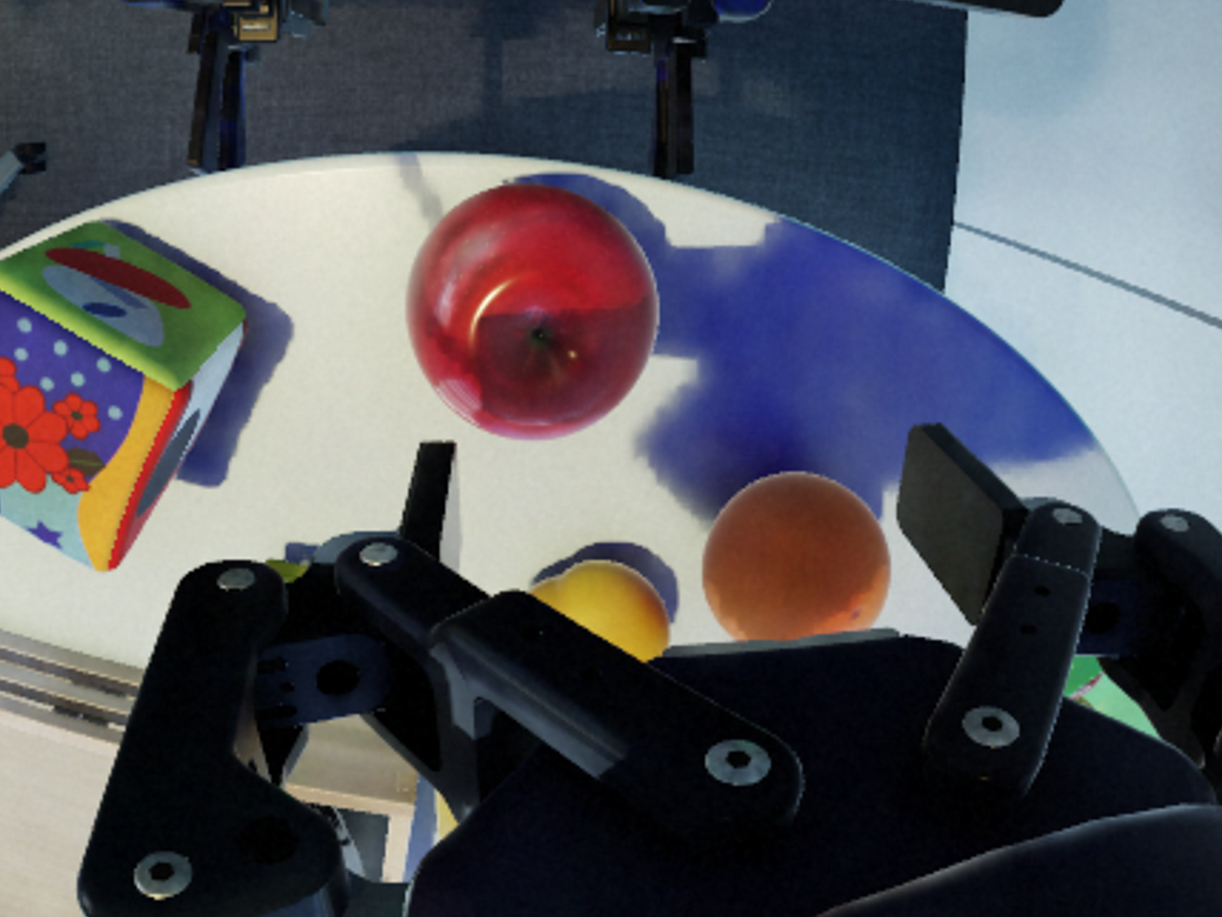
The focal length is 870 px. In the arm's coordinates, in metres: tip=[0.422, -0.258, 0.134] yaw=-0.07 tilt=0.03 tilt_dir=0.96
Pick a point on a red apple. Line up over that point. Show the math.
Red apple: pixel (563, 272)
Going straight down, the gripper lands at: (628, 344)
Gap right in the picture ≈ -0.018 m
Gap up in the picture ≈ 0.022 m
Picture right, in the arm's axes = (cos(yaw), sin(yaw)) = (cos(-0.07), sin(-0.07)) = (0.998, -0.070)
Picture up, in the arm's axes = (-sin(yaw), cos(yaw)) = (0.070, 0.998)
Move = gap right × picture right + gap up × picture up = -0.018 × (0.998, -0.070) + 0.022 × (0.070, 0.998) = (-0.016, 0.023) m
Target = tip + move = (0.422, -0.258) + (-0.016, 0.023) = (0.406, -0.235) m
Length of the move = √((-0.016)² + 0.023²) = 0.028 m
Lined up before the move (within 0.02 m)? 0.028 ≥ 0.02, so no
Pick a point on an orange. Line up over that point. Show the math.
Orange: pixel (829, 567)
Going straight down, the gripper lands at: (628, 344)
Gap right in the picture ≈ 0.070 m
Gap up in the picture ≈ -0.078 m
Picture right, in the arm's axes = (cos(yaw), sin(yaw)) = (cos(-0.07), sin(-0.07)) = (0.998, -0.070)
Picture up, in the arm's axes = (-sin(yaw), cos(yaw)) = (0.070, 0.998)
Move = gap right × picture right + gap up × picture up = 0.070 × (0.998, -0.070) + (-0.078) × (0.070, 0.998) = (0.064, -0.083) m
Target = tip + move = (0.422, -0.258) + (0.064, -0.083) = (0.486, -0.341) m
Length of the move = √(0.064² + (-0.083)²) = 0.105 m
Lined up before the move (within 0.02 m)? 0.105 ≥ 0.02, so no
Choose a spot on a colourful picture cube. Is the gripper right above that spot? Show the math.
Colourful picture cube: pixel (127, 398)
Going straight down, the gripper lands at: (628, 344)
Gap right in the picture ≈ -0.141 m
Gap up in the picture ≈ -0.008 m
Picture right, in the arm's axes = (cos(yaw), sin(yaw)) = (cos(-0.07), sin(-0.07)) = (0.998, -0.070)
Picture up, in the arm's axes = (-sin(yaw), cos(yaw)) = (0.070, 0.998)
Move = gap right × picture right + gap up × picture up = -0.141 × (0.998, -0.070) + (-0.008) × (0.070, 0.998) = (-0.141, 0.002) m
Target = tip + move = (0.422, -0.258) + (-0.141, 0.002) = (0.281, -0.256) m
Length of the move = √((-0.141)² + 0.002²) = 0.141 m
Lined up (within 0.02 m)? 0.141 ≥ 0.02, so no
